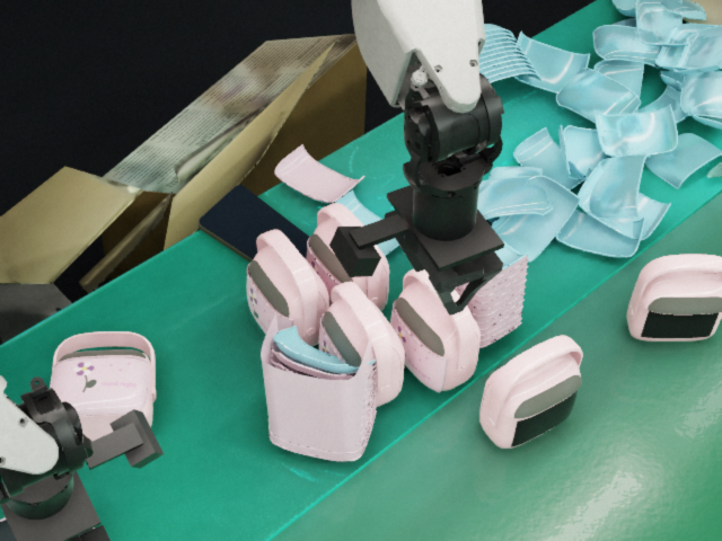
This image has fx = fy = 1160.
Prompt: Looking at this photo, would you say the point at (431, 24) is nearer to the camera than the point at (668, 251)?
Response: yep

Prompt: Of the point at (526, 386) and the point at (165, 156), which is a longer way from the camera?
Response: The point at (165, 156).

Prompt: Quick one: depth of the point at (688, 78)?
Response: It's 161 cm away.

Prompt: What's the camera depth reading for the point at (650, 349)?
Response: I'd estimate 135 cm.

Prompt: Estimate the camera's range to the point at (663, 65).
Response: About 163 cm.

